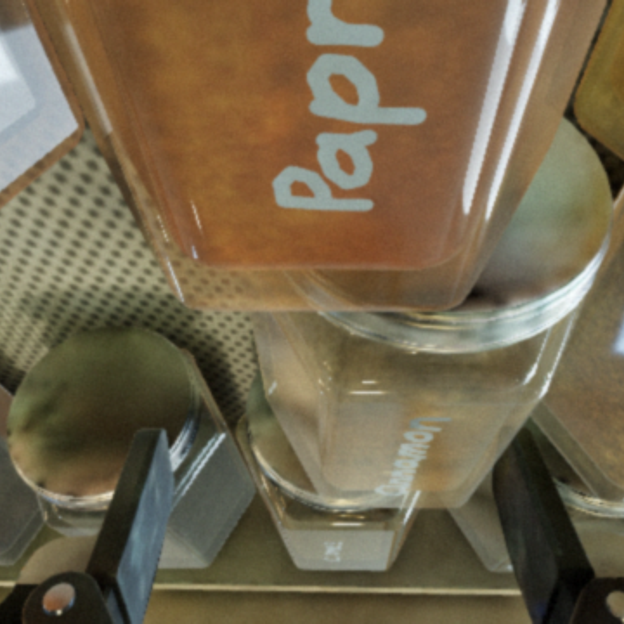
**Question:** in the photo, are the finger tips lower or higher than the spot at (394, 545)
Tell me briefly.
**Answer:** The finger tips are higher in the photo.

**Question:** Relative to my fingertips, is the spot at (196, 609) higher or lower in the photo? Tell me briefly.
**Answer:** The spot at (196, 609) is lower in the photo.

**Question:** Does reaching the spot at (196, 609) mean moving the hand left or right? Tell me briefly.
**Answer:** The spot at (196, 609) lies to the gripper's left.

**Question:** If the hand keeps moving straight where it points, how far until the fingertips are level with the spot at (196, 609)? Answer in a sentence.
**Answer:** Projected onto the approach axis, the distance from the fingertips to the spot at (196, 609) comes to 39 mm.

